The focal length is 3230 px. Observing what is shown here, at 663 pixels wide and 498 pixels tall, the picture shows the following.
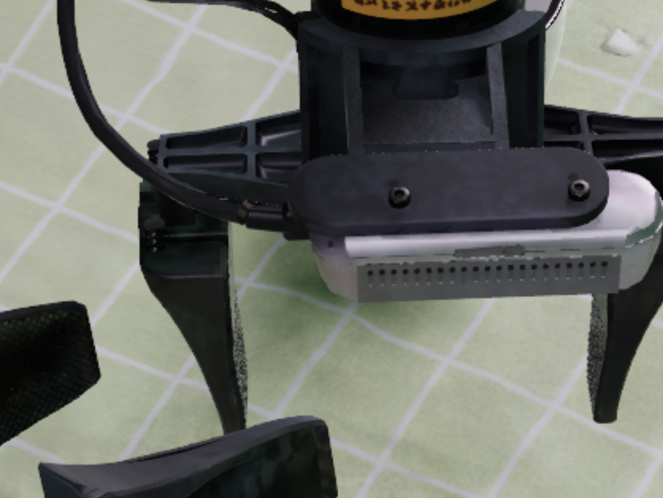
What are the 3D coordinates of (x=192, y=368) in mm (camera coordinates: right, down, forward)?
(-46, 40, 1077)

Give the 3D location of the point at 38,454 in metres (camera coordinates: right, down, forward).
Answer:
(-0.096, 0.067, 1.058)

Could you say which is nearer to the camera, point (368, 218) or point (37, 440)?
point (368, 218)

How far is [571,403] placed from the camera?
3.480 ft

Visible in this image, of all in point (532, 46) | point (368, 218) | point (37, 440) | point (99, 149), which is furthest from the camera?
point (99, 149)

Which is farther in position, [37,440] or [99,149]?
[99,149]

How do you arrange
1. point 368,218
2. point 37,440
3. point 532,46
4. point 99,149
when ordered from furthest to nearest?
point 99,149 > point 37,440 > point 532,46 > point 368,218

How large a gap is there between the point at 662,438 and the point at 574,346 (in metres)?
0.047

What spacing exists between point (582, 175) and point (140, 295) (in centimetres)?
32.2

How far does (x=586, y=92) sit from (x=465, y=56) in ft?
1.058

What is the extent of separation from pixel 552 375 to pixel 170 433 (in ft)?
0.419

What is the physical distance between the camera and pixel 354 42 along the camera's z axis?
838 millimetres

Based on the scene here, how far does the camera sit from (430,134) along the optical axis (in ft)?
2.684

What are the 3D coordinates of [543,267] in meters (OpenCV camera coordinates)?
(0.053, 0.005, 0.808)

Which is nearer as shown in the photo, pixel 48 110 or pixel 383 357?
pixel 383 357

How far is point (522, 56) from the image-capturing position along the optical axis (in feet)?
2.791

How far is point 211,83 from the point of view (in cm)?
116.3

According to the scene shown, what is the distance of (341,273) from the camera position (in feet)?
2.657

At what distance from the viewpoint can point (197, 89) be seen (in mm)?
1161

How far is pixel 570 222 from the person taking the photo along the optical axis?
80.0 cm

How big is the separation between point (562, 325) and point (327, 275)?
0.280 m

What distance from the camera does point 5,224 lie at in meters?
1.124

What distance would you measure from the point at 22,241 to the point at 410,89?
30.7 cm
